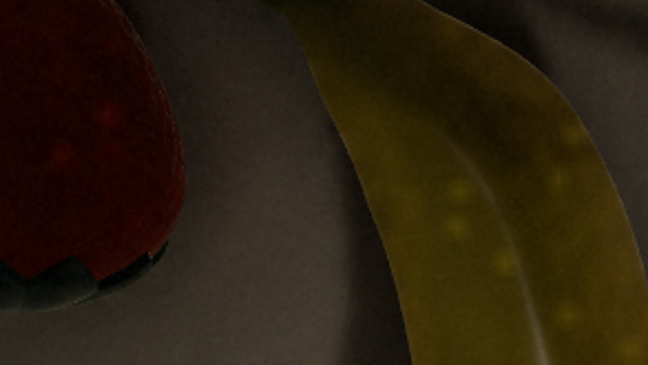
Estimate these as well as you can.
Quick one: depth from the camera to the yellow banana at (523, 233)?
It's roughly 18.4 centimetres from the lens.
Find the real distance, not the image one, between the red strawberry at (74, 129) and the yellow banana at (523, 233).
About 6.0 centimetres, straight-line.
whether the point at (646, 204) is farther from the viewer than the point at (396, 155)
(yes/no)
Yes
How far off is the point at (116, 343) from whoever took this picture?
Looks like 22.8 centimetres.
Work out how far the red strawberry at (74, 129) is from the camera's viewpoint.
It's roughly 18.4 centimetres from the lens.
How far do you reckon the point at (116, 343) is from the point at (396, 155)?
They're about 6.7 centimetres apart.
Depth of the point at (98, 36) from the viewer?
It's roughly 19.0 centimetres from the lens.
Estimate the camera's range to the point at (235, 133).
21.9 centimetres.
